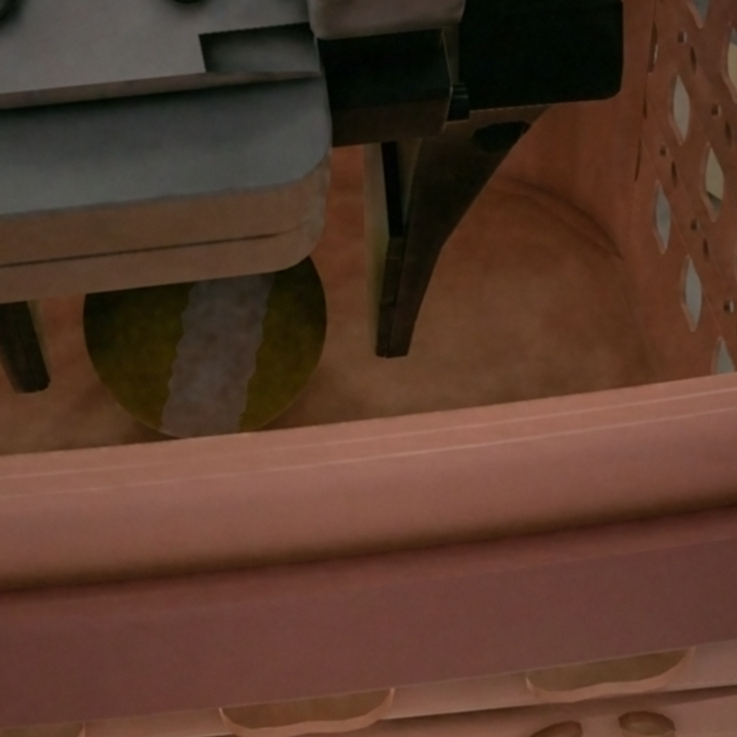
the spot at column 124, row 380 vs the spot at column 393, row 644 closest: spot at column 393, row 644
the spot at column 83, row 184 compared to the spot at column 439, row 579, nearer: spot at column 439, row 579
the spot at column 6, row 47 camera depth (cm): 22
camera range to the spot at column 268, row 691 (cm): 15
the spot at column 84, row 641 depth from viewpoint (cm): 15
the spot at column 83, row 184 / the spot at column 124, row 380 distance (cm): 16
